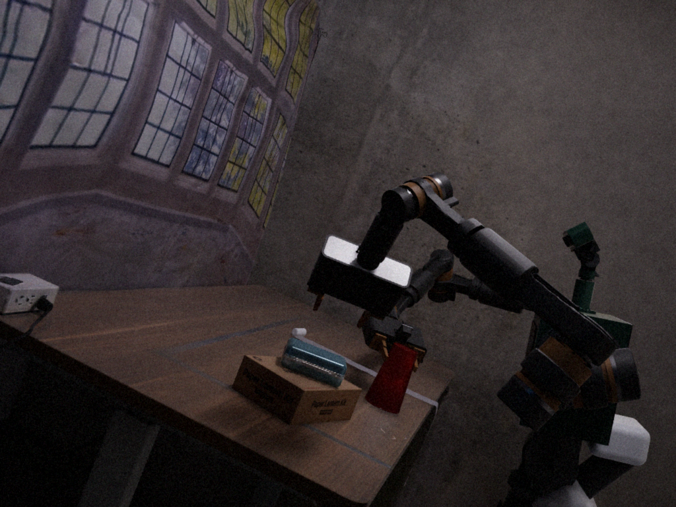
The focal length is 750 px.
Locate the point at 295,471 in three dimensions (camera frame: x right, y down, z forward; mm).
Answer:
(-61, 311, 1070)

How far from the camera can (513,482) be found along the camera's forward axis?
5.283 feet

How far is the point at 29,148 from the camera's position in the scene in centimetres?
124.5

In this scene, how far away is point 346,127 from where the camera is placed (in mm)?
2599

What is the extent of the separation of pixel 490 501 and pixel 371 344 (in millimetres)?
1086

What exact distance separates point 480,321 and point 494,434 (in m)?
0.37

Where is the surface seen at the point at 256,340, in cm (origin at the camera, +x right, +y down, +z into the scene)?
(-19.2, 20.6, 176.8)

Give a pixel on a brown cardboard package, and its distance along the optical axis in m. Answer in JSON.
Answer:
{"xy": [304, 405], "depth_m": 1.270}

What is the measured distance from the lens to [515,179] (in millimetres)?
2461

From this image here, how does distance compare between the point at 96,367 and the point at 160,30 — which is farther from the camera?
the point at 160,30

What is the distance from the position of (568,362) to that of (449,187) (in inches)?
12.24

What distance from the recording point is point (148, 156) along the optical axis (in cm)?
156.0

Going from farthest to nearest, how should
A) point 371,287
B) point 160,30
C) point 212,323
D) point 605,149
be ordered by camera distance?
point 605,149 > point 212,323 > point 160,30 > point 371,287

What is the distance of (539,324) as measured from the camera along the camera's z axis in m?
1.50

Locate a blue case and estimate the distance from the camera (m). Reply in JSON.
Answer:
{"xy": [300, 363], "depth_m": 1.338}

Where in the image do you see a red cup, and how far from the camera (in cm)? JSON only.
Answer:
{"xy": [388, 384], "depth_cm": 158.7}

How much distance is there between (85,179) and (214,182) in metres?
0.54

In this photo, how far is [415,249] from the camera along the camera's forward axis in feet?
8.30

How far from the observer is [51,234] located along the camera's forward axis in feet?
4.63

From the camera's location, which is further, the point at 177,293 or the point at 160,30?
the point at 177,293
